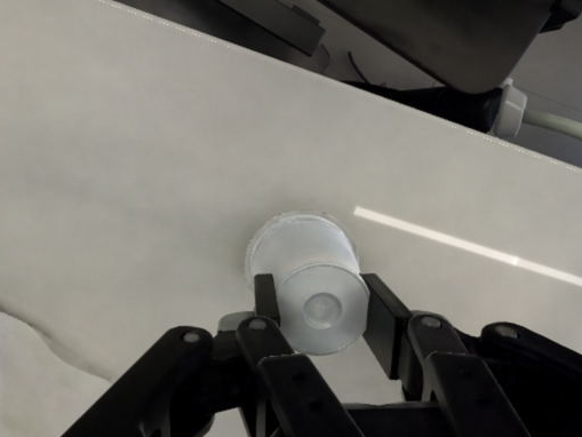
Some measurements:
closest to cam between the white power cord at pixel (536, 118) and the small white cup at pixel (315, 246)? small white cup
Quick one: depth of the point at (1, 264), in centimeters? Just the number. 20.2
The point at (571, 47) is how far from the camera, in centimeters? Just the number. 112.0
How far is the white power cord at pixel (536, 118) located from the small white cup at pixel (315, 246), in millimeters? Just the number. 167
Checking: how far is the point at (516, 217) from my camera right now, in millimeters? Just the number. 240
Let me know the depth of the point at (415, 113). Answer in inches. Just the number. 8.5
